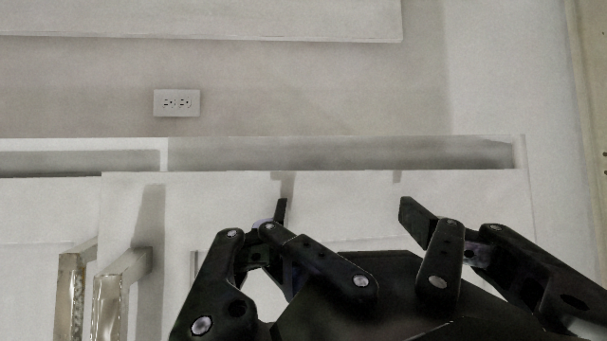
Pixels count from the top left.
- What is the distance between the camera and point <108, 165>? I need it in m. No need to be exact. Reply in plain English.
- The depth of point <108, 165> is 0.21 m.
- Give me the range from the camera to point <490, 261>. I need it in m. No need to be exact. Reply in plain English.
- The picture puts point <490, 261> at a depth of 0.10 m.
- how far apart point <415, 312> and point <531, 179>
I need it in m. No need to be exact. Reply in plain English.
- The estimated distance from point <531, 179> to point <415, 312> is 0.76 m.
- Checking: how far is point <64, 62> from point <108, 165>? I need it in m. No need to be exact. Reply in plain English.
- The 3D distance between point <64, 62> and point <108, 165> comes to 0.57 m.
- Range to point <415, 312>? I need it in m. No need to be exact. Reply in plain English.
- The depth at point <415, 312> is 0.06 m.
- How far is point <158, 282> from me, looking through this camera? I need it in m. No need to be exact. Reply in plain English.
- The picture puts point <158, 282> at a depth of 0.14 m.
